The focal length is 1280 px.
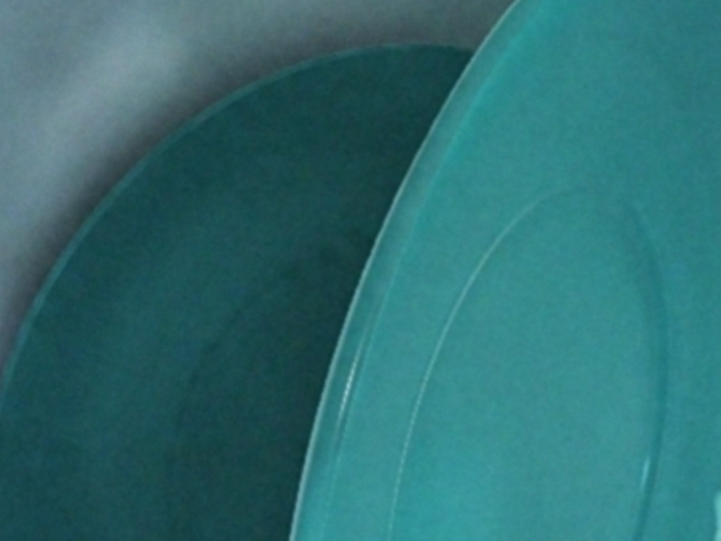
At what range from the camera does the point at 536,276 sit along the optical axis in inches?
4.24

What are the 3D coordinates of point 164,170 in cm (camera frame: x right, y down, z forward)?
(-2.0, -1.0, 12.7)

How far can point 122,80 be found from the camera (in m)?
0.134

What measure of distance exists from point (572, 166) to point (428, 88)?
0.122 ft

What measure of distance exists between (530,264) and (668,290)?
32 mm

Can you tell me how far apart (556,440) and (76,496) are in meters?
0.051

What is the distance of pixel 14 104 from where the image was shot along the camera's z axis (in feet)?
0.423

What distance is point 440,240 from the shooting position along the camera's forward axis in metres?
0.091

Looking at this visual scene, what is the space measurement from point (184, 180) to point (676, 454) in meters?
0.062

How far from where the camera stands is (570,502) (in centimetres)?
12.1

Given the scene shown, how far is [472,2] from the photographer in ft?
0.492

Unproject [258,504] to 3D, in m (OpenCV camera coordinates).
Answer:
(-0.012, 0.027, 0.147)

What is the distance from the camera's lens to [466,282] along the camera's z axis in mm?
96

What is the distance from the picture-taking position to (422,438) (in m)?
0.095

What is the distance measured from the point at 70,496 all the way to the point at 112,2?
51 mm

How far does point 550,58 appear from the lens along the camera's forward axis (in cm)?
9.8

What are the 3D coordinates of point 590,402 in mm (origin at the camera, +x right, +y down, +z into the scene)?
(22, 13, 121)

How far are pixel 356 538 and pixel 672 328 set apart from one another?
0.060 metres
